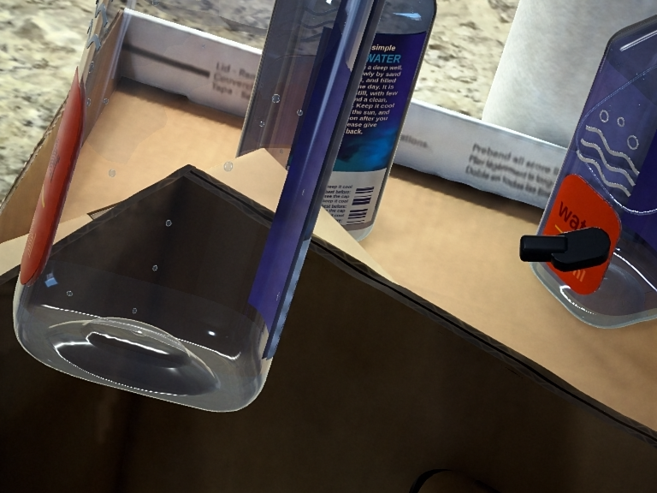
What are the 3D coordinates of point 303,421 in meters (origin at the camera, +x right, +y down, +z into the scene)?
(-0.008, 0.052, 0.751)

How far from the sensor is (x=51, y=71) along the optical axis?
1.223 metres

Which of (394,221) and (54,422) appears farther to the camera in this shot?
(394,221)

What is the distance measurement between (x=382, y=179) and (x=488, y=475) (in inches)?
16.95

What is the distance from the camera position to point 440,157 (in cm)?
121.4

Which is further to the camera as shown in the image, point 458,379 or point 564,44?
point 564,44

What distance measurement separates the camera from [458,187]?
3.998 feet

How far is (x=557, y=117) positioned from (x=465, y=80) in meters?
0.108

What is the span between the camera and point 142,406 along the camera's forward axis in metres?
0.787

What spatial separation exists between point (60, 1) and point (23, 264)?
2.272 feet

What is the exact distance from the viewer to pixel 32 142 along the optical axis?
1173 millimetres

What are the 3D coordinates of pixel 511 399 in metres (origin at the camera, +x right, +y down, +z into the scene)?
(0.051, 0.042, 0.701)

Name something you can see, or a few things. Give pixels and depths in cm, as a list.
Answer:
- bottle (178, 101): 56.5 cm

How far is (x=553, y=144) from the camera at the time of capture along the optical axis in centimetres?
120.2

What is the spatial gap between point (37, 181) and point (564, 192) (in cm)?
23.6

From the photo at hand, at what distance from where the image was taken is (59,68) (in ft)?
4.027

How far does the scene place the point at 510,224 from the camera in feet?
3.947

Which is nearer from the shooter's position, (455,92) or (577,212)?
(577,212)
